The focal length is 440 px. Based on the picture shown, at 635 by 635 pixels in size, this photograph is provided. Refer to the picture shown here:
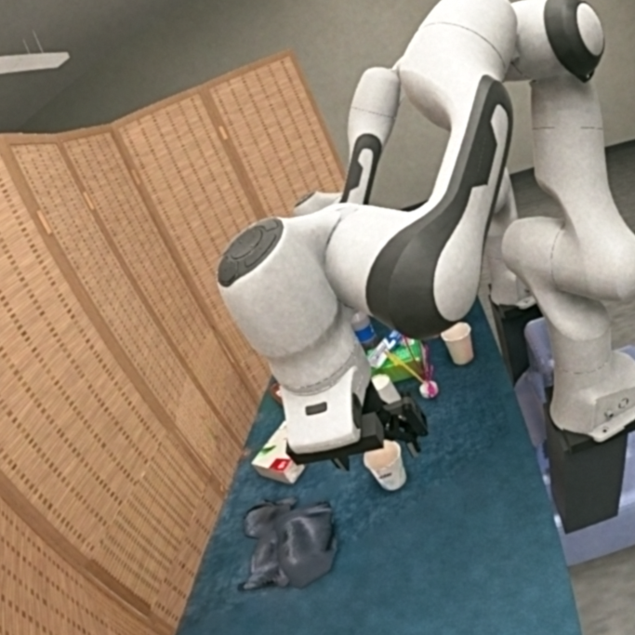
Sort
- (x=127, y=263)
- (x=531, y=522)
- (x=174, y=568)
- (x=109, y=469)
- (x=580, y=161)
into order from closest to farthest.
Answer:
(x=580, y=161) < (x=531, y=522) < (x=109, y=469) < (x=174, y=568) < (x=127, y=263)

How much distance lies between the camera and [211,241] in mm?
1772

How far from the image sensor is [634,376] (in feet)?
2.13

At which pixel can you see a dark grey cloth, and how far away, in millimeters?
[310, 535], 766 millimeters

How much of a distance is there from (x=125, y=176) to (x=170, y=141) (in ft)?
0.88

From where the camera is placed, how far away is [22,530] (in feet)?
2.03

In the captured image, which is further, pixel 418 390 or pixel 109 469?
pixel 418 390

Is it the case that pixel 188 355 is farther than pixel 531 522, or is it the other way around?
pixel 188 355

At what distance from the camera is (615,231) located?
0.50m

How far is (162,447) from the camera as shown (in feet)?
3.44

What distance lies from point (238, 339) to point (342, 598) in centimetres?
134.5

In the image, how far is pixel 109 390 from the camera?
3.098 ft

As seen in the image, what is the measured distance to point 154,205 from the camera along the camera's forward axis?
1598mm

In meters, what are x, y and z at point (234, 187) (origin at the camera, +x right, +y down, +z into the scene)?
(-0.357, -0.560, 1.824)

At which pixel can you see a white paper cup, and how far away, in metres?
(394, 478), 0.799 metres

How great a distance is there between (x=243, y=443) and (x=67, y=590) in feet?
3.44

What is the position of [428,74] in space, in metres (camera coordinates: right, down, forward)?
(0.106, -0.234, 0.373)

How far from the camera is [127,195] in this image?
1.45 metres

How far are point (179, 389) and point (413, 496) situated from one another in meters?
0.80
